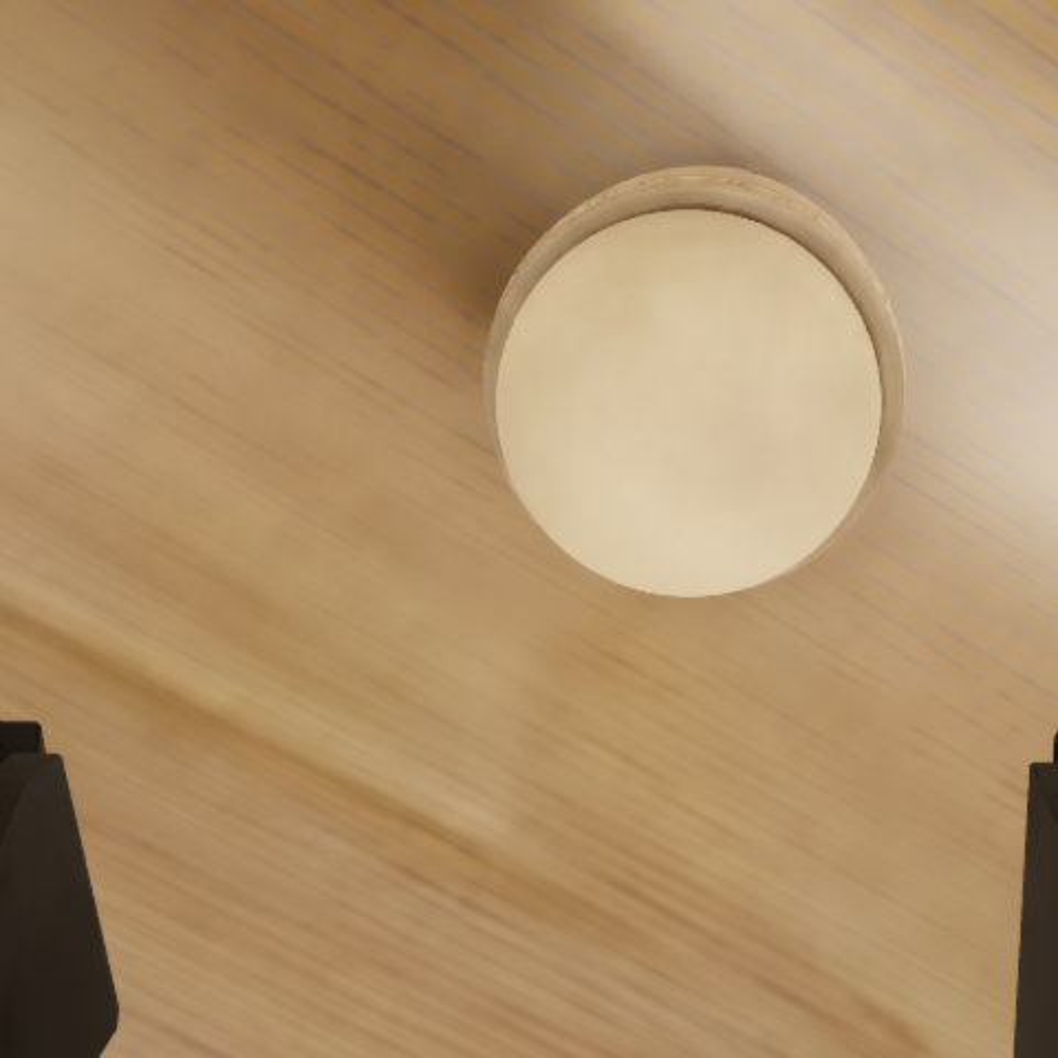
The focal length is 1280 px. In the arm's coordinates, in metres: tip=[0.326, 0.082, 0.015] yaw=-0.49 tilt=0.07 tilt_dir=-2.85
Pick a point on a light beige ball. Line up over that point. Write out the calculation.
Light beige ball: pixel (746, 360)
Spot straight below the gripper: (647, 553)
Error right in the image ≈ 0.010 m
Error up in the image ≈ 0.020 m
Image right, in the arm's axes = (cos(yaw), sin(yaw)) = (cos(-0.49), sin(-0.49)) = (0.882, -0.471)
Image up, in the arm's axes = (-sin(yaw), cos(yaw)) = (0.471, 0.882)
Move = error right × image right + error up × image up = 0.010 × (0.882, -0.471) + 0.020 × (0.471, 0.882) = (0.018, 0.013) m
Goal = tip + move = (0.326, 0.082) + (0.018, 0.013) = (0.344, 0.095) m
Length of the move = √(0.018² + 0.013²) = 0.022 m
Lined up to begin with (within 0.02 m)? 0.022 ≥ 0.02, so no
